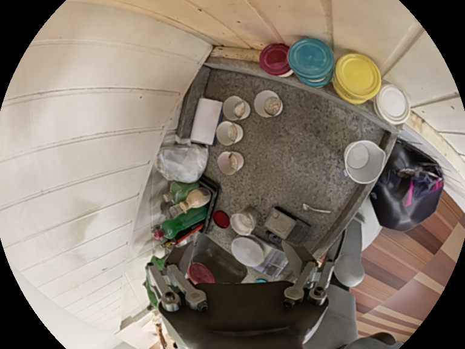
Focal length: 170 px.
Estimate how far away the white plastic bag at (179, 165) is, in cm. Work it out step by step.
Actual size ≈ 12.9 cm
Endpoints: (177, 181), (182, 145)
Size in pixels = √((182 − 177)² + (181 − 145)²) = 36 px
Distance = focal length × actual size / size in pixels = 170 × 12.9 / 36 = 60.9 cm
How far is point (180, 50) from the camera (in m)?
0.337
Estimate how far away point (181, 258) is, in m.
0.119
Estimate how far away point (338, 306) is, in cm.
31.6
